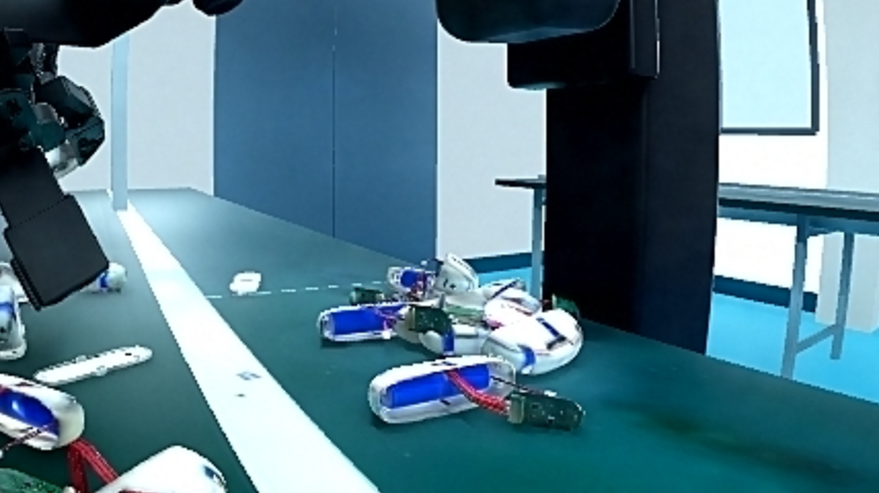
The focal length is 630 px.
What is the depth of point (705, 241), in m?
0.670
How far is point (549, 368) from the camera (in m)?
0.431
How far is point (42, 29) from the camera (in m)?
0.243
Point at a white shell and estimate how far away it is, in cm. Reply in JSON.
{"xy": [432, 385], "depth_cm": 37.0}
